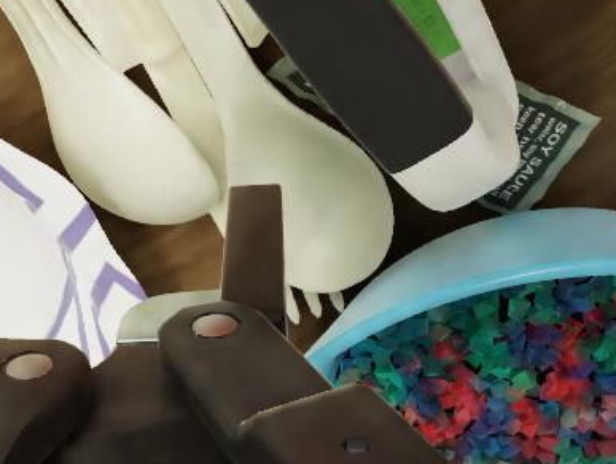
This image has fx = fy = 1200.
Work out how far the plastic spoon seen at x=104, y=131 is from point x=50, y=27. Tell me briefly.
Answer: About 2.6 centimeters.
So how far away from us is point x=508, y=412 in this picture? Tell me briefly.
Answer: Around 31.8 centimeters.
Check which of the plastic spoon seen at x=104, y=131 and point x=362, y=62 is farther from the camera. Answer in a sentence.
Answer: My answer is the plastic spoon seen at x=104, y=131.
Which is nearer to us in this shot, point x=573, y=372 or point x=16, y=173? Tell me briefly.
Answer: Point x=16, y=173, it seems.
